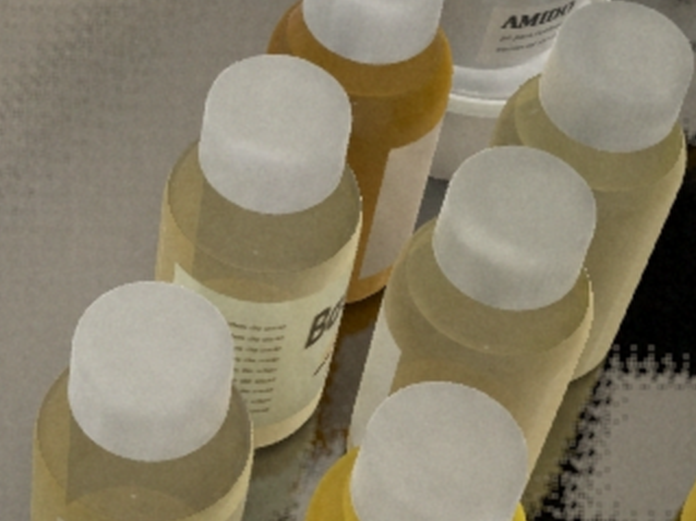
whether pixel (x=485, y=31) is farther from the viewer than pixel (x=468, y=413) yes
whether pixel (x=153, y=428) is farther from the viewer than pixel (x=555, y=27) no
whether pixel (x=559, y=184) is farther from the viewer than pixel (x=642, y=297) no
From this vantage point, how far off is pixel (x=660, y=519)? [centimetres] 45.4 cm
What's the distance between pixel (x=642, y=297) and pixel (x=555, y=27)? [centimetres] 7.3 cm
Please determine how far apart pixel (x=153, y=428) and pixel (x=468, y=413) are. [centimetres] 5.5 cm
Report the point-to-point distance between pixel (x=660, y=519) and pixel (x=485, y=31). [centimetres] 12.1 cm
